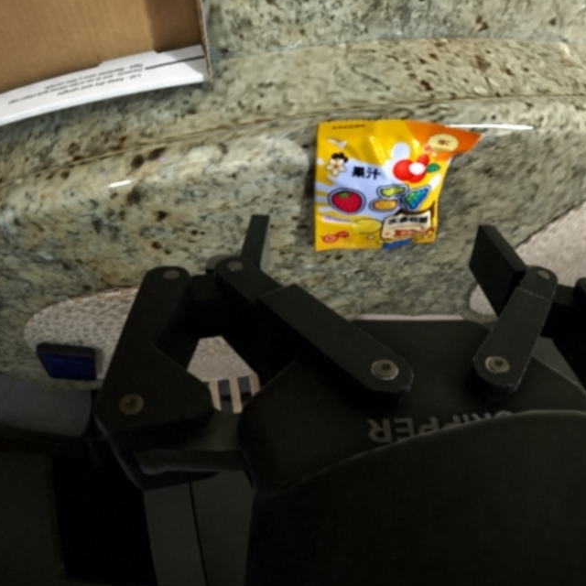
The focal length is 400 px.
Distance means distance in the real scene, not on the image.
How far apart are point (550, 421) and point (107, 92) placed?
0.28 m

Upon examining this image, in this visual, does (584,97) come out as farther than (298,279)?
No

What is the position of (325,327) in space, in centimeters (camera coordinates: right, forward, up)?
(0.7, 9.0, -0.8)

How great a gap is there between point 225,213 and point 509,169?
0.20m

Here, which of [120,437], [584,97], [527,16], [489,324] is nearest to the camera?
[120,437]

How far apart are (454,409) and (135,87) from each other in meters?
0.25

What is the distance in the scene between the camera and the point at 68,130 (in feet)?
0.78

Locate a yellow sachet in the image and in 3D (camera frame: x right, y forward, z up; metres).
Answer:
[398,198], at (0.061, 0.221, 0.054)

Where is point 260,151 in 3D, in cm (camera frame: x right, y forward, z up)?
(-1.8, 20.4, 7.5)

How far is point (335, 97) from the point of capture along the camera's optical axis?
230mm

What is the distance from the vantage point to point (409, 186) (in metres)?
0.21

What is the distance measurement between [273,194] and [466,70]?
0.17 metres

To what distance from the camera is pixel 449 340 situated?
0.311 feet

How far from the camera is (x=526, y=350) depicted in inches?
3.21

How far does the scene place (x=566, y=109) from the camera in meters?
0.20

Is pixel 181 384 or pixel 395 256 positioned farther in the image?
pixel 395 256

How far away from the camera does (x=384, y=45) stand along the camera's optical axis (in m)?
0.25

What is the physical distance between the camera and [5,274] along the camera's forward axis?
26.2 cm
